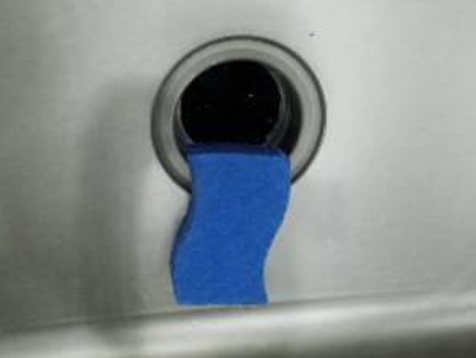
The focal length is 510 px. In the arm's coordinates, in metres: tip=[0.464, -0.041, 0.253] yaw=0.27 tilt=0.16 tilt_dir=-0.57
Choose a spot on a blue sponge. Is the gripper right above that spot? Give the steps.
Blue sponge: pixel (225, 257)
Spot straight below the gripper: (181, 33)
Offset right in the picture: about 0.025 m
Offset up in the picture: about -0.146 m
Picture right, in the arm's axes = (cos(yaw), sin(yaw)) = (cos(0.27), sin(0.27)) = (0.964, 0.267)
Picture up, in the arm's axes = (-sin(yaw), cos(yaw)) = (-0.267, 0.964)
Move = offset right * picture right + offset up * picture up = 0.025 * (0.964, 0.267) + (-0.146) * (-0.267, 0.964) = (0.063, -0.134) m
New position = tip + move = (0.464, -0.041) + (0.063, -0.134) = (0.527, -0.175) m
Distance to move = sqrt(0.063^2 + (-0.134)^2) = 0.148 m
Lined up (within 0.02 m)? 0.148 >= 0.02, so no
